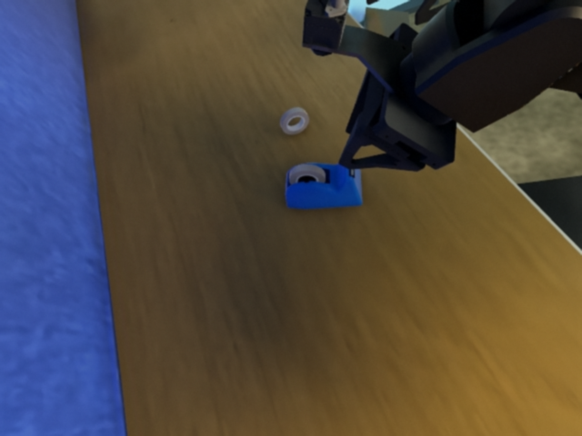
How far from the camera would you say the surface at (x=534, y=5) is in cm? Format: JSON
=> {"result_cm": 15.3}
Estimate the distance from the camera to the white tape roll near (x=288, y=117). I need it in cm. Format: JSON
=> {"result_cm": 49.4}
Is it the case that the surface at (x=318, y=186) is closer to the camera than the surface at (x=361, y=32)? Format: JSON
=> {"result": false}
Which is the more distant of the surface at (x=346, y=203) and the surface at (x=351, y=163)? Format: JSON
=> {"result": "surface at (x=346, y=203)"}
